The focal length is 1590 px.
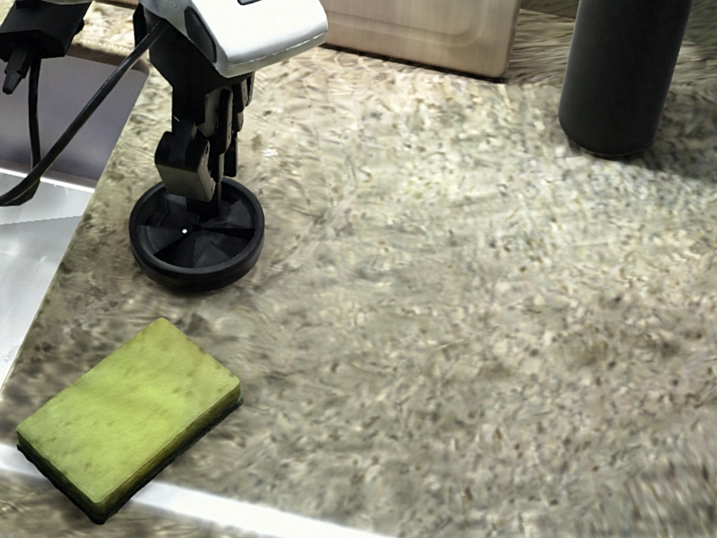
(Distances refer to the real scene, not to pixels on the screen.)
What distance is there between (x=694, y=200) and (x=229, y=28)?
0.383 m

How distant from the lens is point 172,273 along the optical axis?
98.5 centimetres

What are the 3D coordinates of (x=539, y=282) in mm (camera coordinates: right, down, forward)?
(115, 9, 1017)

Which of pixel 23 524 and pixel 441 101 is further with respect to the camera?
pixel 441 101

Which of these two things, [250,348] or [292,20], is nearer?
[292,20]

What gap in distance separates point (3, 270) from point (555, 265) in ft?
1.427

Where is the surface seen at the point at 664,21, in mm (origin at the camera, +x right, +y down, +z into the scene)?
(190, -153, 989)

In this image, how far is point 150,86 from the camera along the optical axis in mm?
1111

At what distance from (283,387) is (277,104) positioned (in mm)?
237

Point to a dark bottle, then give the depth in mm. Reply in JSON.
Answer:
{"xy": [628, 40], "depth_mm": 1000}

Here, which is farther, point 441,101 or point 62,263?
point 441,101

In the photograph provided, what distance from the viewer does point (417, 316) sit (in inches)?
39.22

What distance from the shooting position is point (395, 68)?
1132mm

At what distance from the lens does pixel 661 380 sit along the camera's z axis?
974 millimetres

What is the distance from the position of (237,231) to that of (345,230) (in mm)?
72

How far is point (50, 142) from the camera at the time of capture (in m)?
1.231

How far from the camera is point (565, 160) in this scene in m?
1.084

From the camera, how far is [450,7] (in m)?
1.092

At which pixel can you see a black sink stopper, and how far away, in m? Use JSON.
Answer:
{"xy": [165, 233], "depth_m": 1.009}

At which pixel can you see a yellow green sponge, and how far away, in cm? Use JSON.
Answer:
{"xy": [108, 406], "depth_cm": 92.2}
